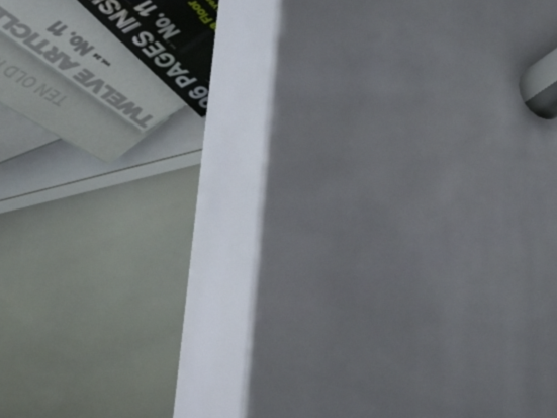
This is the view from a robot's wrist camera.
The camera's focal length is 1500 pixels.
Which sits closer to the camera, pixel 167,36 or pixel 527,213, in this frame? Pixel 527,213 is in front.
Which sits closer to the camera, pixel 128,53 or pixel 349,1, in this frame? Pixel 349,1 is in front.
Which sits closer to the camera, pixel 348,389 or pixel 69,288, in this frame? Pixel 348,389 is in front.
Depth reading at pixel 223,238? It's 18.1 cm away.
